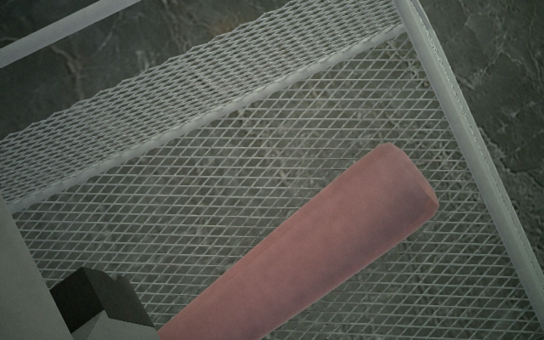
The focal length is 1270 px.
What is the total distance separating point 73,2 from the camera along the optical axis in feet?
2.36

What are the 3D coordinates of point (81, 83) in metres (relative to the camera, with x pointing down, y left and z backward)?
(-0.049, 0.107, -0.713)

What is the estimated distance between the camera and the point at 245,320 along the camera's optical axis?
35.7cm

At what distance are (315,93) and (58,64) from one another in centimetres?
15.1

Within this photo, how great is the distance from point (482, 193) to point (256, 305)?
10.5 centimetres

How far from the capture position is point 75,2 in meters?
0.72

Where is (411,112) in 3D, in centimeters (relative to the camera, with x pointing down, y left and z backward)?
(-3.0, -7.3, -66.4)

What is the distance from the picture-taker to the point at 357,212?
348 mm

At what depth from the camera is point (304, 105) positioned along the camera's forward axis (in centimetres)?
67.9

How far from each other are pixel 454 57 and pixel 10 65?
0.25 metres

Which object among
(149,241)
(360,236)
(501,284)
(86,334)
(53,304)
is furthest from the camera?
(149,241)

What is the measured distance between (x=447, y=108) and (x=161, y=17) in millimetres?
450

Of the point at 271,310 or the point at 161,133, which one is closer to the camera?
the point at 271,310

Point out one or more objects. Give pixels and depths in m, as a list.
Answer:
- white mesh basket (456, 103): 0.273 m

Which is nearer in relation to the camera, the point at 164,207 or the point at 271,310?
the point at 271,310

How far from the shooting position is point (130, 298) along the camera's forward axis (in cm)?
19.7

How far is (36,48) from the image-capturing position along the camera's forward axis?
304mm

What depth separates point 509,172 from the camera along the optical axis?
0.65 m
